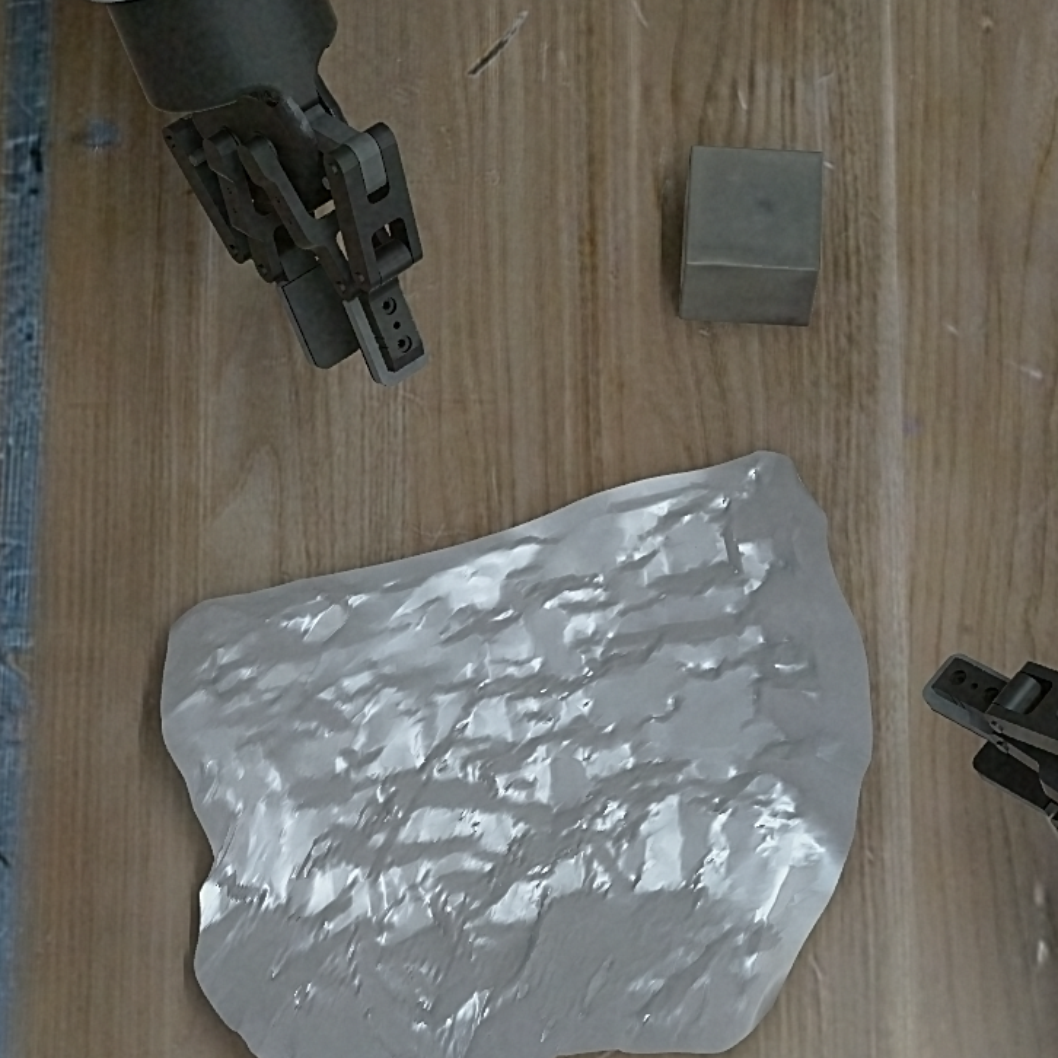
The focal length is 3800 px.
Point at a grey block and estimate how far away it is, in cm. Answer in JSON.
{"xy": [745, 236], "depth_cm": 150.6}
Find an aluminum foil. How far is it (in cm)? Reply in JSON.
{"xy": [633, 771], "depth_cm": 147.3}
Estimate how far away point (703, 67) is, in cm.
159.6
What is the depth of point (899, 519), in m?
1.51
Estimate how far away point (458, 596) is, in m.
1.50
